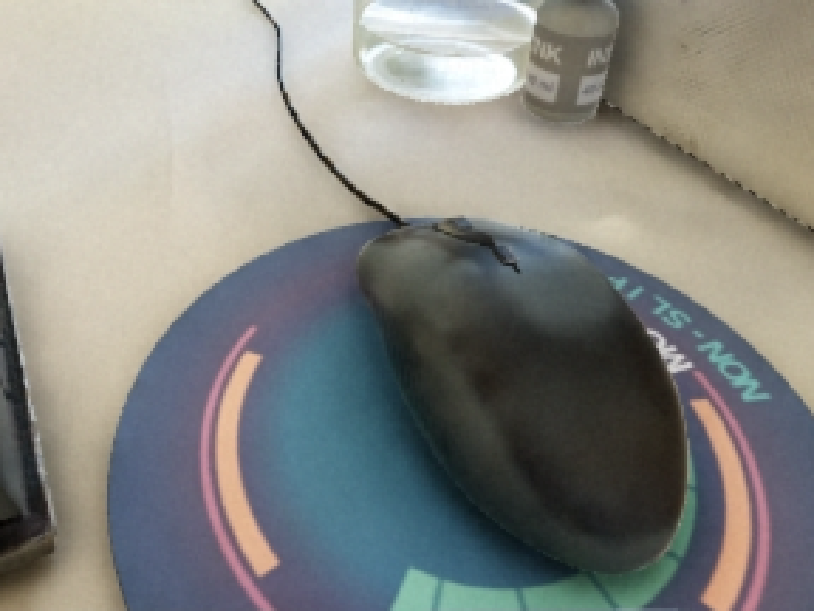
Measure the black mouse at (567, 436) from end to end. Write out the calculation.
Physical size: about 10.5 cm
Edges: (437, 220), (646, 568)
Size in pixels = sqrt((646 - 437)^2 + (568 - 220)^2) = 406 px
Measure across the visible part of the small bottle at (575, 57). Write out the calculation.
Physical size: about 3.4 cm
Edges: (531, 49), (607, 64)
Size in pixels = sqrt((607 - 531)^2 + (64 - 49)^2) = 77 px
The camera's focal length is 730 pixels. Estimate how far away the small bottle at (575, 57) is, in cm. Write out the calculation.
Distance = focal length * physical size / size in pixels = 730 * 3.4 / 77 = 32.2 cm
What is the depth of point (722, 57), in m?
0.294
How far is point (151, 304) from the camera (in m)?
0.242
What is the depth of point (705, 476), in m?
0.188
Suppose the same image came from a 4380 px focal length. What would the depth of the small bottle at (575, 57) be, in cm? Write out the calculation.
Distance = focal length * physical size / size in pixels = 4380 * 3.4 / 77 = 193.4 cm
